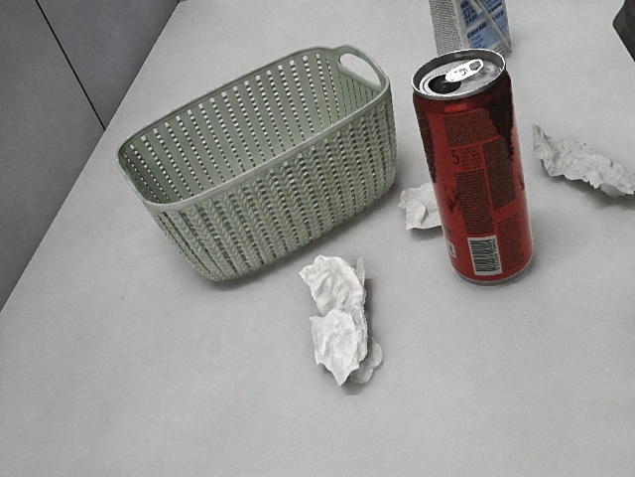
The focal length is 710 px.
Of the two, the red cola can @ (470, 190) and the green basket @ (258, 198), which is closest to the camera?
the red cola can
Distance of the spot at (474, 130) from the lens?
approx. 40.0 centimetres
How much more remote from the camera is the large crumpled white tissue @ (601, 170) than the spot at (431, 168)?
approx. 7.1 centimetres
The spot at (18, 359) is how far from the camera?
approx. 56.4 centimetres
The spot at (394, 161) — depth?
approx. 57.3 centimetres
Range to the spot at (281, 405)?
approx. 45.0 centimetres
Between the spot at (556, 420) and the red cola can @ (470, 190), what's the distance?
approx. 13.9 centimetres
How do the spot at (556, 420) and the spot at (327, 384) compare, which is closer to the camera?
the spot at (556, 420)
